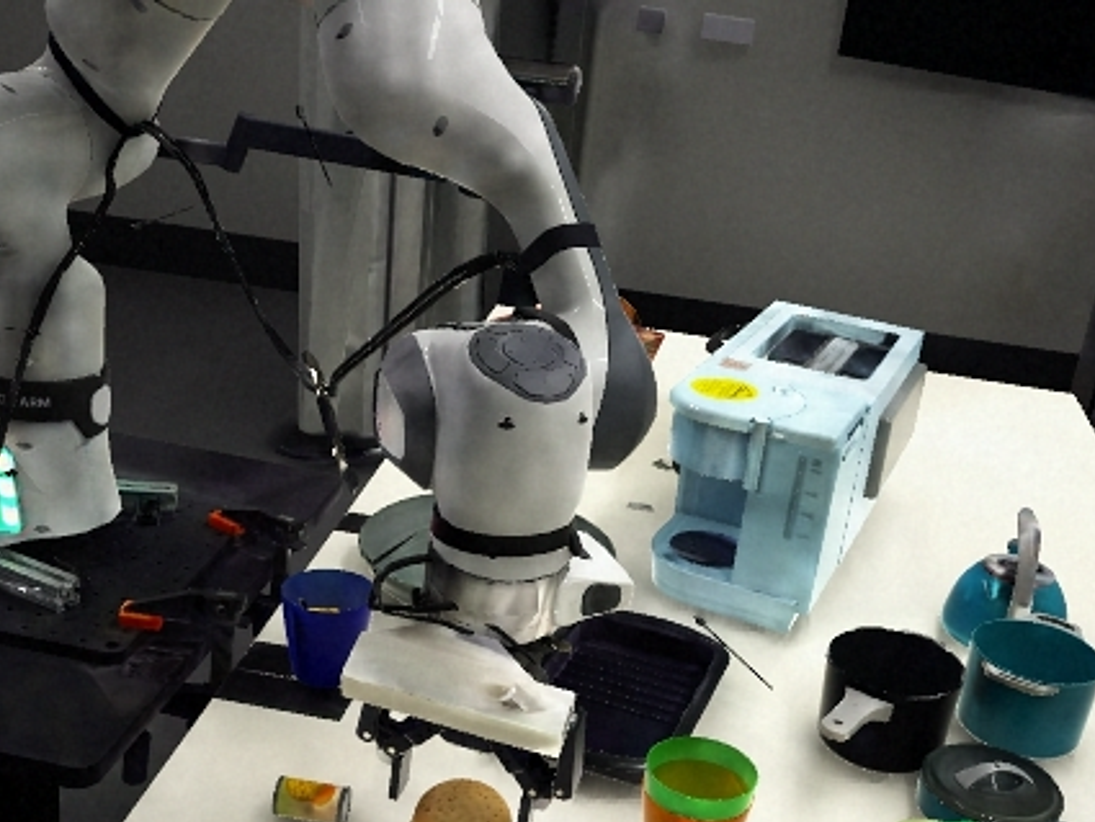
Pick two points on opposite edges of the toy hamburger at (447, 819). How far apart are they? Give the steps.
True size ≈ 6.6 cm
Endpoints: (412, 819), (512, 819)
Apparent size = 512 - 412 = 100 px
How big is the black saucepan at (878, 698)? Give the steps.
True size ≈ 10.8 cm
Endpoints: (822, 689), (954, 711)
Apparent size = √((954 - 822)² + (711 - 689)²) = 134 px
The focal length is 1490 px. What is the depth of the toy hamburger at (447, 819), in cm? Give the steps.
Depth = focal length × true size / apparent size = 1490 × 6.6 / 100 = 98.3 cm
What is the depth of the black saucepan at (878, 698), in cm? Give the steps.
Depth = focal length × true size / apparent size = 1490 × 10.8 / 134 = 120.1 cm
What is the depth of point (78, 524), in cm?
131.7
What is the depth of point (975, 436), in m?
2.038
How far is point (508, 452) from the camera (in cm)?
82.6
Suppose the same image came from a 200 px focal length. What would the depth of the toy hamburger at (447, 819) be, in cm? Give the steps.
Depth = focal length × true size / apparent size = 200 × 6.6 / 100 = 13.2 cm
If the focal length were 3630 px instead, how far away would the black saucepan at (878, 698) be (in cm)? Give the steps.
Depth = focal length × true size / apparent size = 3630 × 10.8 / 134 = 292.6 cm
